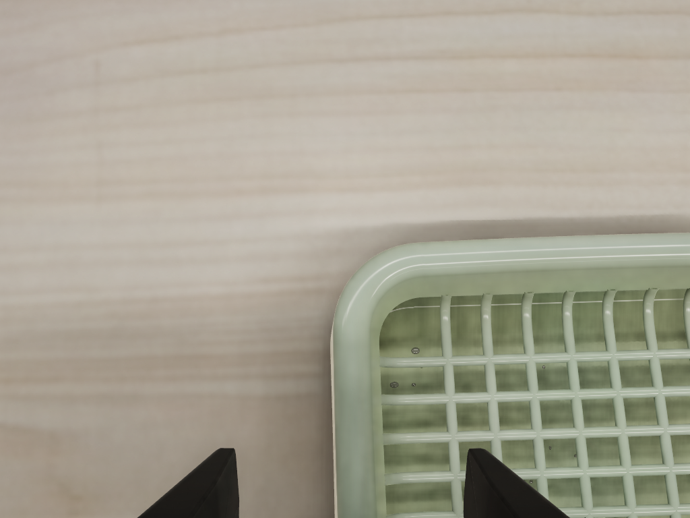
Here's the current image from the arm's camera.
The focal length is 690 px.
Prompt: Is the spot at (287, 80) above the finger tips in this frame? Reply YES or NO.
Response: YES

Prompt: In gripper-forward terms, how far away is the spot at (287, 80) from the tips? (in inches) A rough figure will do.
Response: 4

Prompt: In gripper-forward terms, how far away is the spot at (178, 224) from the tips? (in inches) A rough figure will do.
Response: 3

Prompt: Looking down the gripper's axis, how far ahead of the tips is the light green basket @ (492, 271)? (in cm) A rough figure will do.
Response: 4

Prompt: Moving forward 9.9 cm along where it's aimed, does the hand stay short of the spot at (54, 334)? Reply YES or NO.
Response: NO

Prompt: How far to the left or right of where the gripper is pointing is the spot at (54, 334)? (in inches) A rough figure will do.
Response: left by 3

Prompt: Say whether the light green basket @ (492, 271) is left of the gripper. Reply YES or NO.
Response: NO

